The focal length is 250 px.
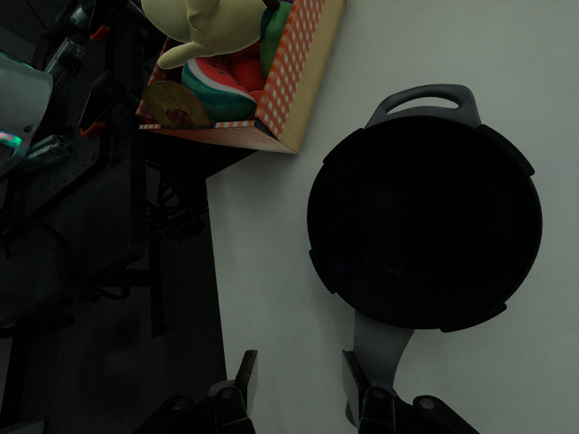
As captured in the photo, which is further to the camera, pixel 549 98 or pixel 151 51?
pixel 151 51

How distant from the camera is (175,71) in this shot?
0.299 meters

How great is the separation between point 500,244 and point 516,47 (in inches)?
6.95

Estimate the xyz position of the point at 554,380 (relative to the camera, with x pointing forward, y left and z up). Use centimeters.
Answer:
(15.6, -16.5, -10.1)

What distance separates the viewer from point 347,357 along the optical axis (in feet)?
0.474

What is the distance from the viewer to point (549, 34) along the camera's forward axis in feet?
0.651

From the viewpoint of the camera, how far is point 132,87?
0.305 meters

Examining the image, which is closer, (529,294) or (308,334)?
(529,294)

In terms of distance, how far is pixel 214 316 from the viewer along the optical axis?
1251 millimetres

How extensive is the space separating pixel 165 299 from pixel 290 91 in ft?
5.024

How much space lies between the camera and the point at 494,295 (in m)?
0.116

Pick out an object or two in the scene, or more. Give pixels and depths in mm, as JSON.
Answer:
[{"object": "black saucepan", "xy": [377, 201], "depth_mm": 217}, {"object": "red checkered basket", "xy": [272, 132], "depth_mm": 217}]

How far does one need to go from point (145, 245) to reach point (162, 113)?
0.473ft

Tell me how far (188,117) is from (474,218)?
0.318 m

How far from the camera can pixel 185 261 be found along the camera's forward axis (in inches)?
56.76

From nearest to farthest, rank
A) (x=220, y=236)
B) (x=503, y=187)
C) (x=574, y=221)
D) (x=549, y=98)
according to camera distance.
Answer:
(x=503, y=187)
(x=574, y=221)
(x=549, y=98)
(x=220, y=236)

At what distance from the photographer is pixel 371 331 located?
0.148 m

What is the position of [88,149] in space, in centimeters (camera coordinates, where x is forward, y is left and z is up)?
(34.3, 27.5, 9.2)
